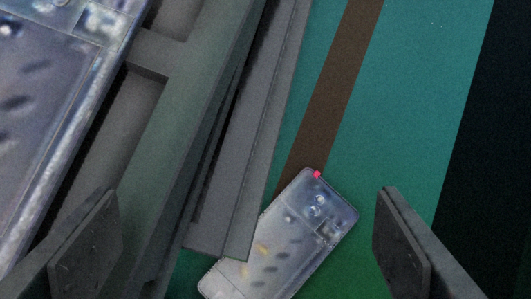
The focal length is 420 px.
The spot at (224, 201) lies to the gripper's left.
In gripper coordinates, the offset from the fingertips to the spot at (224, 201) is 2.2 cm left, 5.7 cm down and 12.6 cm forward.
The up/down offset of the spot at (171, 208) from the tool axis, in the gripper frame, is 2.2 cm down.
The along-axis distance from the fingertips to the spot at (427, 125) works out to 30.7 cm.
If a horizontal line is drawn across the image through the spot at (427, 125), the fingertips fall below it.
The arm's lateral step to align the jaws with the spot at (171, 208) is 3.9 cm left.
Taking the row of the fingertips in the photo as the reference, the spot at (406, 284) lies below it.
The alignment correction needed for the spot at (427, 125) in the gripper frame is 18.3 cm right and 5.6 cm down.
